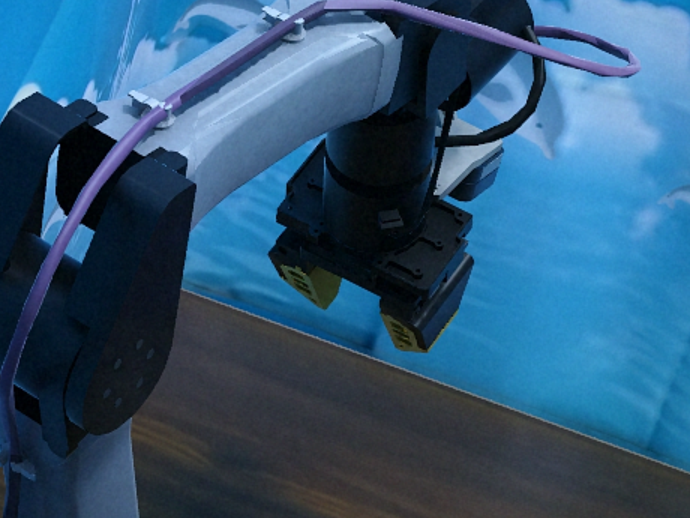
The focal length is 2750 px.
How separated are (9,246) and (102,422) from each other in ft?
0.290

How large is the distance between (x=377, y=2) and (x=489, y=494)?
553 millimetres

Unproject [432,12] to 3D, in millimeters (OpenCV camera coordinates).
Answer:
(42, -118, 1316)

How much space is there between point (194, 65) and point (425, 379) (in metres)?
0.639

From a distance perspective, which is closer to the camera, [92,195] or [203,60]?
[92,195]

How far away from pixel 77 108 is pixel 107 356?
11.2cm

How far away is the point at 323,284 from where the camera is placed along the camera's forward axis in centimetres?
154.1

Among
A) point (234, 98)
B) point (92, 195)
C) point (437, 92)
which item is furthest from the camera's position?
point (437, 92)

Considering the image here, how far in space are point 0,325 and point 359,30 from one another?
0.749ft

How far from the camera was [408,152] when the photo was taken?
1.411m

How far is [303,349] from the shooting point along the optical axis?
6.128 ft

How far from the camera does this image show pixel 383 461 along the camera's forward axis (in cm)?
178.8

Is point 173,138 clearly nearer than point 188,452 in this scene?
Yes

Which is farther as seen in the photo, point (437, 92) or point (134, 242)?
point (437, 92)

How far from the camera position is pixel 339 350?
6.146ft

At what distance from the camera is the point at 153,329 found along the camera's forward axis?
121.9 cm

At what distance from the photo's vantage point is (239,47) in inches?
50.32

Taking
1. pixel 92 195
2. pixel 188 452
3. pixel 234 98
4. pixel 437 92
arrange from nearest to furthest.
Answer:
pixel 92 195, pixel 234 98, pixel 437 92, pixel 188 452

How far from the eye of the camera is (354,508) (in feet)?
5.729

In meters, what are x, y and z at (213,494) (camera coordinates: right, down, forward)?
(-0.083, 0.148, 1.733)

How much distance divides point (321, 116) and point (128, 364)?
16.7cm

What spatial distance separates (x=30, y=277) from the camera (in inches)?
47.82

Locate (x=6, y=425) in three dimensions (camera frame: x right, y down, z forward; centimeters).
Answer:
(-15.2, 7.5, 123.6)
